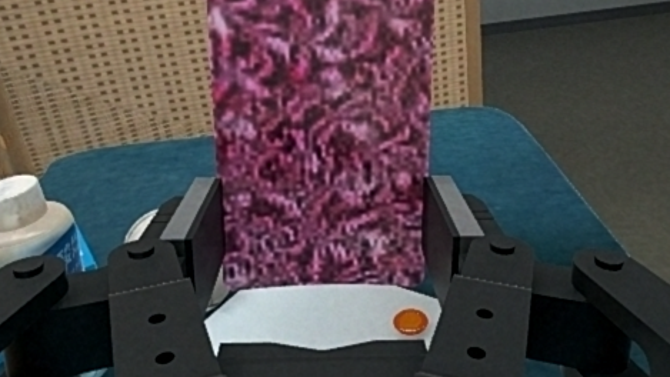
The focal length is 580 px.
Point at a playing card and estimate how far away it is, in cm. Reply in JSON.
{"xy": [286, 56], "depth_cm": 14.5}
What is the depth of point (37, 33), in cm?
107.0
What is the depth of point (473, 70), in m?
1.29
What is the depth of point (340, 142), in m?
0.15
